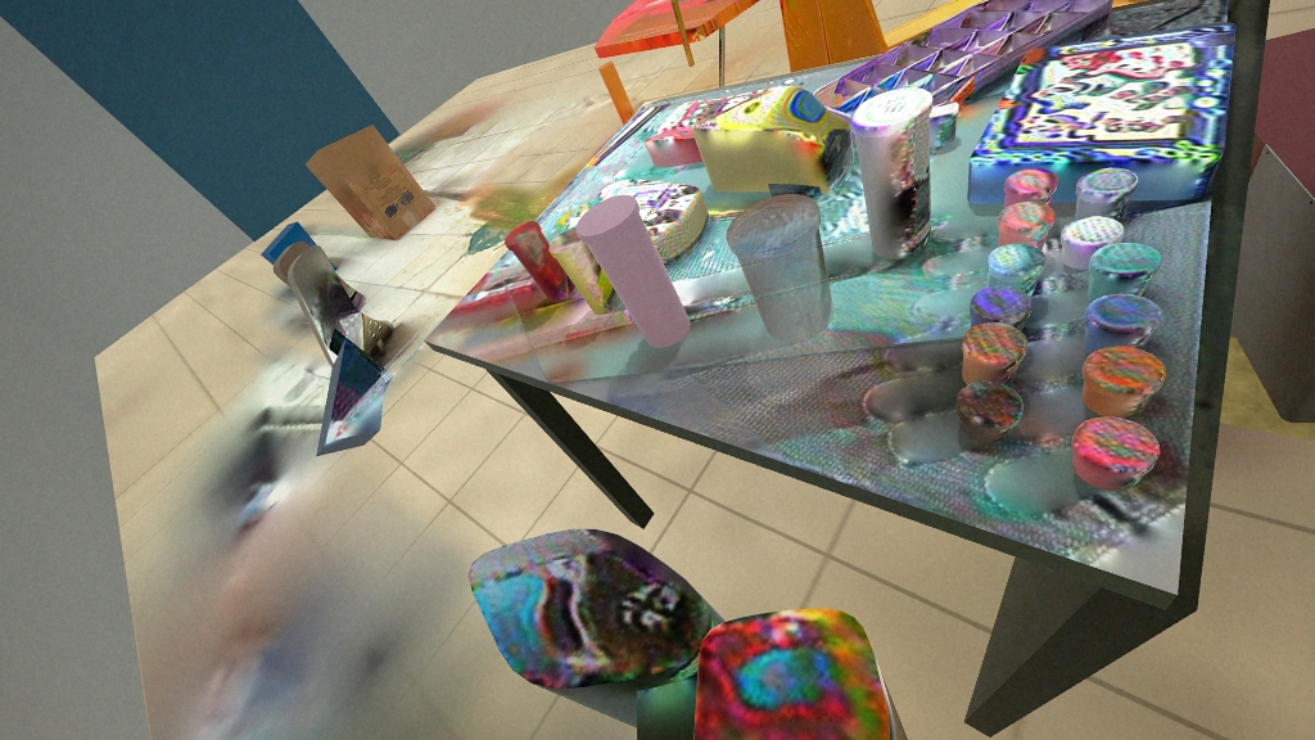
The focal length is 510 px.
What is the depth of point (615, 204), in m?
0.405
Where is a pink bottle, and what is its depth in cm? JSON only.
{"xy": [627, 257], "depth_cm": 40.2}
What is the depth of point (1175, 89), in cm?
38.6
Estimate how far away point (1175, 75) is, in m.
0.396
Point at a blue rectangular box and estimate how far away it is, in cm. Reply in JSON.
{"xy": [1052, 111], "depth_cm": 41.9}
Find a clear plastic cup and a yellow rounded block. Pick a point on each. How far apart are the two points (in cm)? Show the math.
Clear plastic cup: at (785, 265), depth: about 35.6 cm
Yellow rounded block: at (750, 154), depth: about 55.4 cm
Gap in the image plane: about 16.2 cm
Depth gap = 55.4 - 35.6 = 19.8 cm
Straight-line distance = sqrt(gap in the image plane^2 + depth gap^2) = sqrt(16.2^2 + 19.8^2) = 25.6 cm
